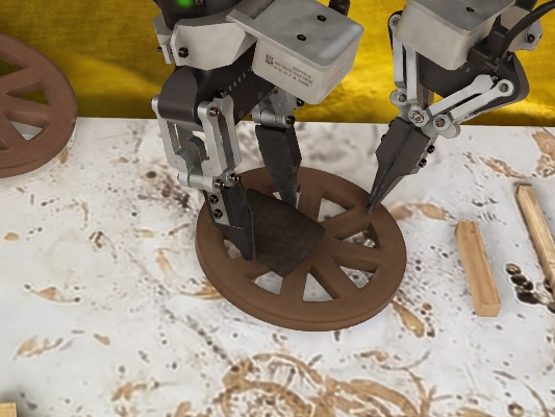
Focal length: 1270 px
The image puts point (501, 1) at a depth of 0.717 m.
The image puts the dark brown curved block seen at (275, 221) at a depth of 0.753 m.
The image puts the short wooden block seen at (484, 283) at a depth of 0.769 m.
